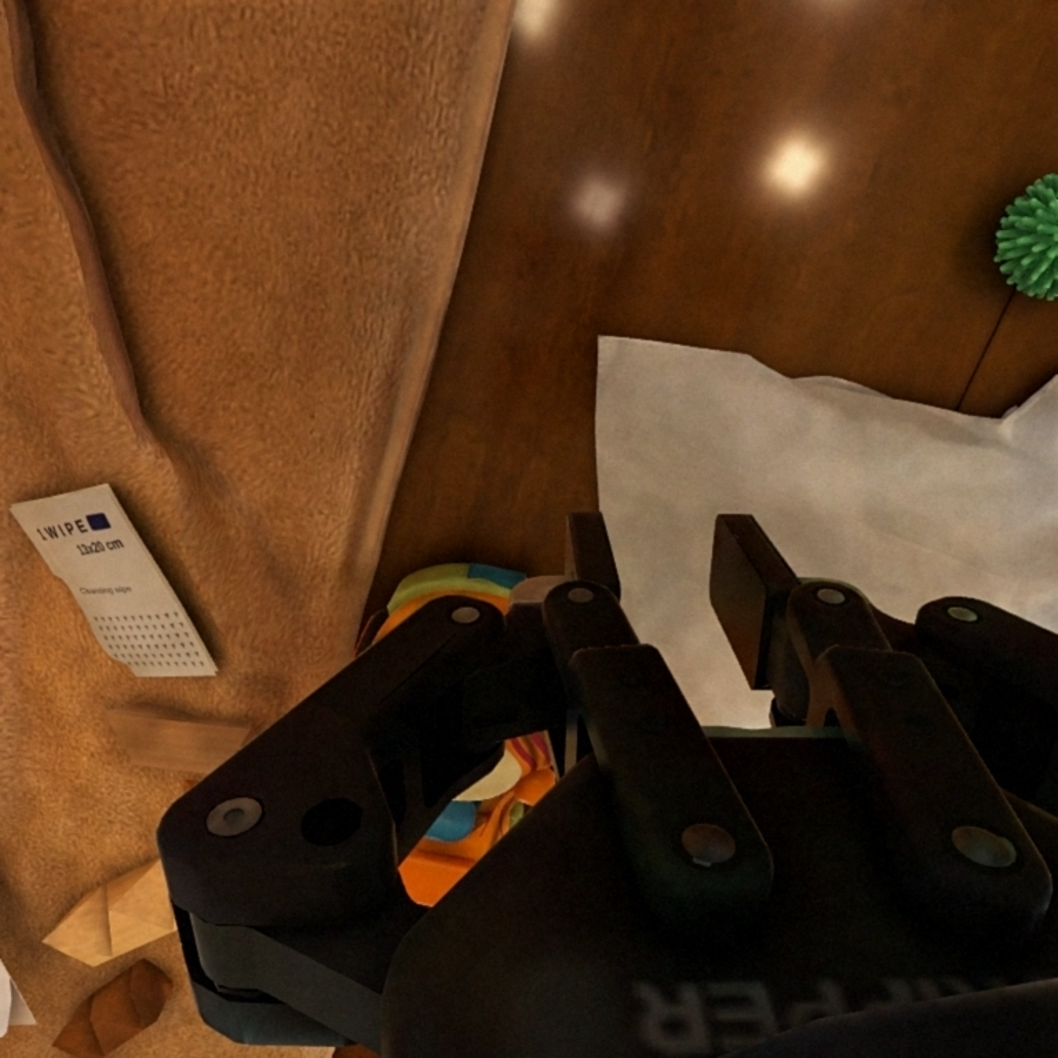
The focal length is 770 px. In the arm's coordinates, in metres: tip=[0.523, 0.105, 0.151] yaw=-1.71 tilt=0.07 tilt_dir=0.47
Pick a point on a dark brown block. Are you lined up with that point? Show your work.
Dark brown block: pixel (121, 1010)
Spot straight below the gripper: (613, 432)
Offset right in the picture ~ -0.221 m
Offset up in the picture ~ -0.276 m
Picture right, in the arm's axes = (cos(yaw), sin(yaw)) = (cos(-1.71), sin(-1.71)) = (-0.139, -0.990)
Picture up, in the arm's axes = (-sin(yaw), cos(yaw)) = (0.990, -0.139)
Move = offset right * picture right + offset up * picture up = -0.221 * (-0.139, -0.990) + (-0.276) * (0.990, -0.139) = (-0.243, 0.257) m
New position = tip + move = (0.523, 0.105) + (-0.243, 0.257) = (0.280, 0.362) m
Distance to move = sqrt((-0.243)**2 + 0.257**2) = 0.354 m
Lined up (within 0.02 m)? 0.354 >= 0.02, so no
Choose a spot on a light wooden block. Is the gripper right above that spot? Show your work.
Light wooden block: pixel (126, 914)
Spot straight below the gripper: (613, 432)
Offset right in the picture ~ -0.203 m
Offset up in the picture ~ -0.209 m
Picture right, in the arm's axes = (cos(yaw), sin(yaw)) = (cos(-1.71), sin(-1.71)) = (-0.139, -0.990)
Picture up, in the arm's axes = (-sin(yaw), cos(yaw)) = (0.990, -0.139)
Move = offset right * picture right + offset up * picture up = -0.203 * (-0.139, -0.990) + (-0.209) * (0.990, -0.139) = (-0.179, 0.230) m
New position = tip + move = (0.523, 0.105) + (-0.179, 0.230) = (0.344, 0.335) m
Distance to move = sqrt((-0.179)**2 + 0.230**2) = 0.291 m
Lined up (within 0.02 m)? 0.291 >= 0.02, so no
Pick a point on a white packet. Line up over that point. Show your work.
White packet: pixel (130, 588)
Spot straight below the gripper: (613, 432)
Offset right in the picture ~ -0.174 m
Offset up in the picture ~ -0.054 m
Picture right, in the arm's axes = (cos(yaw), sin(yaw)) = (cos(-1.71), sin(-1.71)) = (-0.139, -0.990)
Picture up, in the arm's axes = (-sin(yaw), cos(yaw)) = (0.990, -0.139)
Move = offset right * picture right + offset up * picture up = -0.174 * (-0.139, -0.990) + (-0.054) * (0.990, -0.139) = (-0.029, 0.180) m
New position = tip + move = (0.523, 0.105) + (-0.029, 0.180) = (0.494, 0.285) m
Distance to move = sqrt((-0.029)**2 + 0.180**2) = 0.182 m
Lined up already (within 0.02 m)? 0.182 >= 0.02, so no
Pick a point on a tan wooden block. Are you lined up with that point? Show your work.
Tan wooden block: pixel (167, 743)
Spot straight below the gripper: (613, 432)
Offset right in the picture ~ -0.172 m
Offset up in the picture ~ -0.121 m
Picture right, in the arm's axes = (cos(yaw), sin(yaw)) = (cos(-1.71), sin(-1.71)) = (-0.139, -0.990)
Picture up, in the arm's axes = (-sin(yaw), cos(yaw)) = (0.990, -0.139)
Move = offset right * picture right + offset up * picture up = -0.172 * (-0.139, -0.990) + (-0.121) * (0.990, -0.139) = (-0.096, 0.187) m
New position = tip + move = (0.523, 0.105) + (-0.096, 0.187) = (0.427, 0.292) m
Distance to move = sqrt((-0.096)**2 + 0.187**2) = 0.210 m
Lined up (within 0.02 m)? 0.210 >= 0.02, so no
